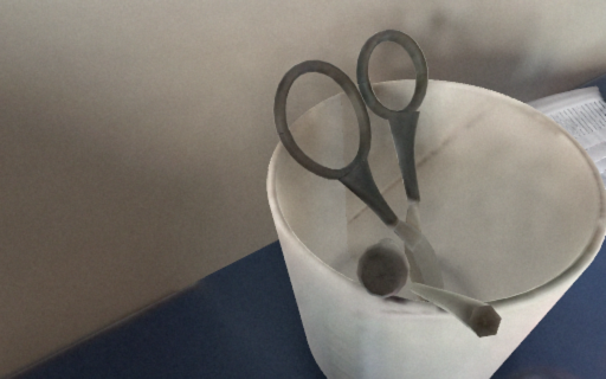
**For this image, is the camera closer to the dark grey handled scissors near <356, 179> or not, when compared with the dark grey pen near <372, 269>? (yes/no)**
no

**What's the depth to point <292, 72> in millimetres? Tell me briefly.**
99 millimeters from the camera.

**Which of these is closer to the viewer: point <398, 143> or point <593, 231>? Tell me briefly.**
Point <593, 231>.

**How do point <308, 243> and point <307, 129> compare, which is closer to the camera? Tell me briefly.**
Pretty sure it's point <307, 129>.

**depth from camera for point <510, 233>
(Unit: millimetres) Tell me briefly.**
Looks like 125 millimeters.

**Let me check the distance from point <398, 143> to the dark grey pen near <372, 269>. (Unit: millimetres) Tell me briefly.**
Around 63 millimeters.

